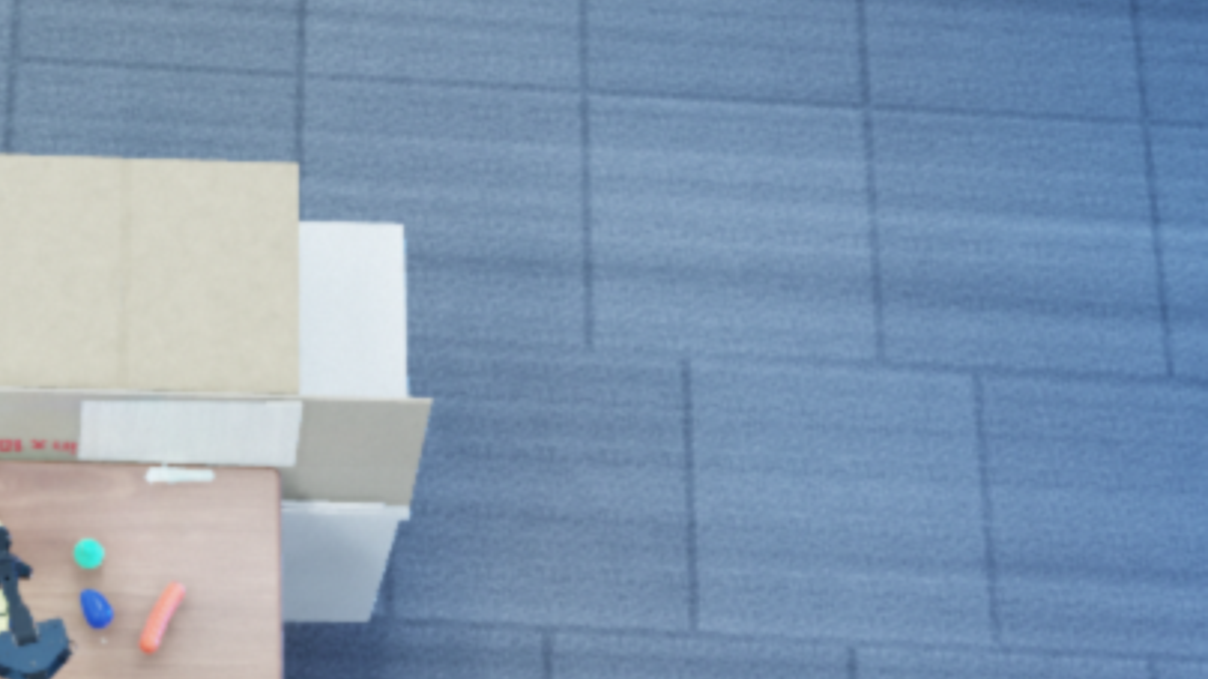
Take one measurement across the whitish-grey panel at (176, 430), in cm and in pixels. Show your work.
True span: about 30.6 cm
Edge pixels: (80, 427), (298, 435)
Span in the image = sqrt((298 - 80)^2 + (435 - 427)^2) = 218 px
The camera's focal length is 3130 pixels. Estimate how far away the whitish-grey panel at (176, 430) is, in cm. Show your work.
Depth = focal length * true span / span in the image = 3130 * 30.6 / 218 = 439.3 cm
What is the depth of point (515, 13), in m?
5.542
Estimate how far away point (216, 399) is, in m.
4.331
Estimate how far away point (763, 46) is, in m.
5.549
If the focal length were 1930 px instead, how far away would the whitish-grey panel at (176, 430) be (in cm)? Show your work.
Depth = focal length * true span / span in the image = 1930 * 30.6 / 218 = 270.9 cm
